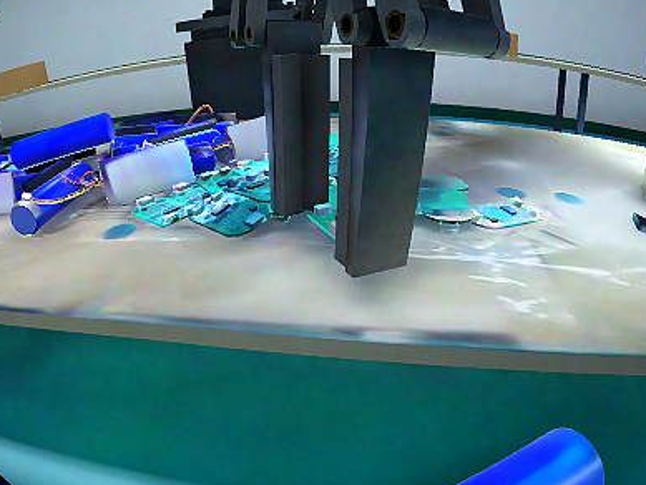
Looking at this photo, what's the depth of point (339, 231)?
1) 9 centimetres
2) 14 centimetres
-> 2
What's the z-distance of point (337, 256) from the camera?
1) 14 centimetres
2) 26 centimetres
3) 49 centimetres
4) 7 centimetres
-> 1
Tell me the distance from the viewpoint to the turquoise circuit board at pixel (442, 213).
1) 65 centimetres
2) 35 centimetres
3) 19 centimetres
4) 10 centimetres
-> 3
Quick sanity check: point (185, 158) more than 10 centimetres out from the camera?
1) Yes
2) No
-> 1
What's the distance to point (313, 143) from the camera position?
1) 8 centimetres
2) 17 centimetres
-> 2
